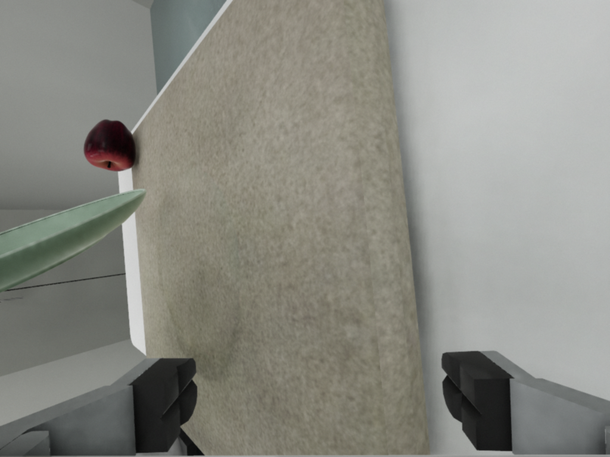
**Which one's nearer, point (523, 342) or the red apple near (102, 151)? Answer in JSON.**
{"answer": "point (523, 342)"}

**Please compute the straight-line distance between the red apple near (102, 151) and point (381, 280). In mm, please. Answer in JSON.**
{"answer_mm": 437}

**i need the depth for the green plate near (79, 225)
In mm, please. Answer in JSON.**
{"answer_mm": 139}

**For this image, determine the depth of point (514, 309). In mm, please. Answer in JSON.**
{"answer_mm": 141}

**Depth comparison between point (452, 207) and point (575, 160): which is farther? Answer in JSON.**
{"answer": "point (452, 207)"}

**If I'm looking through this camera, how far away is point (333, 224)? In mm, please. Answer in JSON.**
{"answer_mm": 159}

